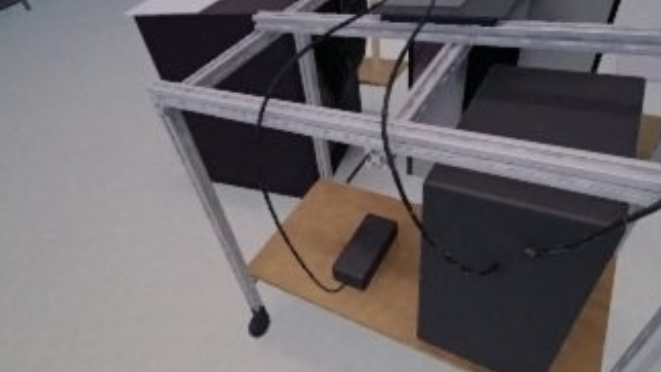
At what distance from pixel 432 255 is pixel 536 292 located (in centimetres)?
10.4

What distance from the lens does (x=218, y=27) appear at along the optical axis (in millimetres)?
845

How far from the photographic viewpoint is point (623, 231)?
323 millimetres

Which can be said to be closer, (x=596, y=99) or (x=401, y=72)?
(x=596, y=99)

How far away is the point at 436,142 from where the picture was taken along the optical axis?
0.316 m

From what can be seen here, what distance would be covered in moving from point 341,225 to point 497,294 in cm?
37.7

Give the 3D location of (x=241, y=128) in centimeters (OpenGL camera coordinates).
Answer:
(-22.6, 14.3, -101.5)

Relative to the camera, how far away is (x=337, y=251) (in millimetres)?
728

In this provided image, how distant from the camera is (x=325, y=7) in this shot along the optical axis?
0.884 metres

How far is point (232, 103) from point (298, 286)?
375 mm

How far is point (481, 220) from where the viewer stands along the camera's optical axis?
0.383 m

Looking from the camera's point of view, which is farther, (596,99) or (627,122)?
(596,99)

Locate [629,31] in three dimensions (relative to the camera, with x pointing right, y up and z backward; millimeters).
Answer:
(272, 140, -402)

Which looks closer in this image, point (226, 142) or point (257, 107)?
point (257, 107)

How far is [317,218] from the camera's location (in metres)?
0.797

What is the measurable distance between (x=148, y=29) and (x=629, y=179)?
3.120 ft

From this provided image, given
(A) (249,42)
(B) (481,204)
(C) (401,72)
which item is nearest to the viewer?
(B) (481,204)

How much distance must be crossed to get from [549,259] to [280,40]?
0.634m

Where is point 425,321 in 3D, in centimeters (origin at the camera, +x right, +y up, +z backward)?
(12.5, -18.0, -53.9)

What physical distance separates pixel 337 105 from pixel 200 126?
37.2 cm

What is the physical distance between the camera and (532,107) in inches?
18.03

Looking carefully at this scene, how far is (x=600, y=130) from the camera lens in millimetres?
415

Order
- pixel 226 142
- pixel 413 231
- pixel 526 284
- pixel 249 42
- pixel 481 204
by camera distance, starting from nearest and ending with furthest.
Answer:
pixel 481 204 < pixel 526 284 < pixel 249 42 < pixel 413 231 < pixel 226 142
